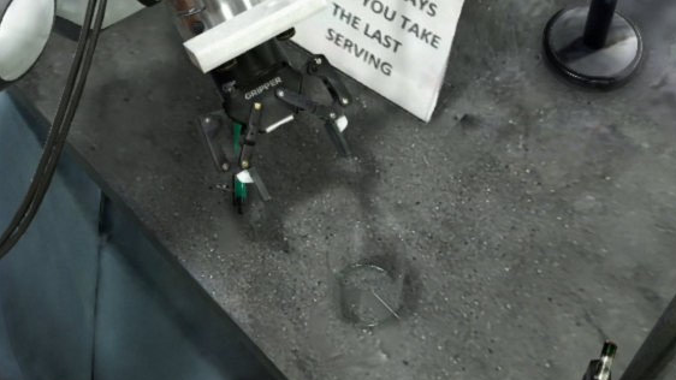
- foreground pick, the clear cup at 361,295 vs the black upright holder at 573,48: The clear cup
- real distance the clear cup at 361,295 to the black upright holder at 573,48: 0.43 m
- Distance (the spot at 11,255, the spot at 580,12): 0.72 m
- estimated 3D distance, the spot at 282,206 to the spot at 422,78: 0.21 m
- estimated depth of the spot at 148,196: 1.62 m
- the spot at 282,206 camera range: 1.61 m
